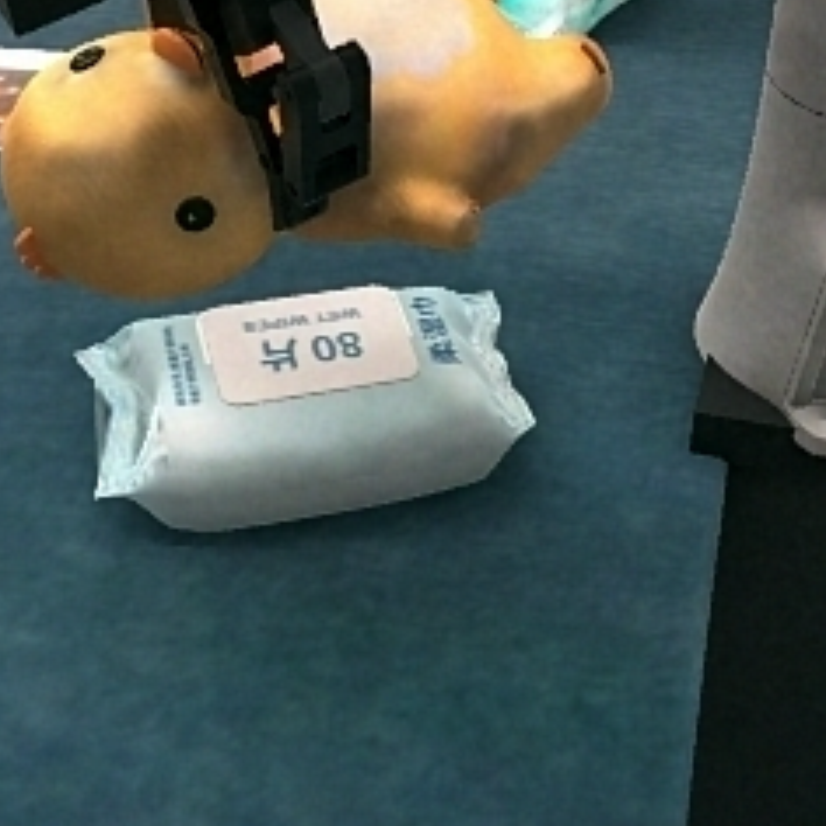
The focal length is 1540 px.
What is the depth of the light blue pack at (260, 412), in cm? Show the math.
Real span: about 18.9 cm
Endpoints: (98, 436), (507, 376)
Span in pixels = sqrt((507 - 98)^2 + (436 - 376)^2) = 413 px
Depth = focal length * real span / span in pixels = 1540 * 18.9 / 413 = 70.5 cm
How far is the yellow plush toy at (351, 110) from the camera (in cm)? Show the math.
Real span: about 21.1 cm
Endpoints: (3, 188), (605, 55)
Span in pixels = sqrt((605 - 3)^2 + (188 - 55)^2) = 617 px
Depth = focal length * real span / span in pixels = 1540 * 21.1 / 617 = 52.7 cm
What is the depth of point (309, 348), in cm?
69.9
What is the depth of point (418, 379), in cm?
69.0
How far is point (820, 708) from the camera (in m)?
0.838
